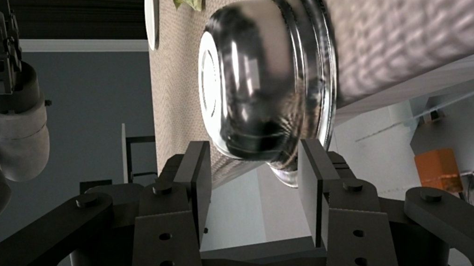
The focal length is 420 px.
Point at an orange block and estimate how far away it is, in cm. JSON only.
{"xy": [429, 170], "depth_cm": 105.6}
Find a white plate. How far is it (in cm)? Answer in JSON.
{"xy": [149, 8], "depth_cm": 101.5}
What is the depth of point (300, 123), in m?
0.215
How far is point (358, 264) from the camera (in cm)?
7.5
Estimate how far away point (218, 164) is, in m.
0.446
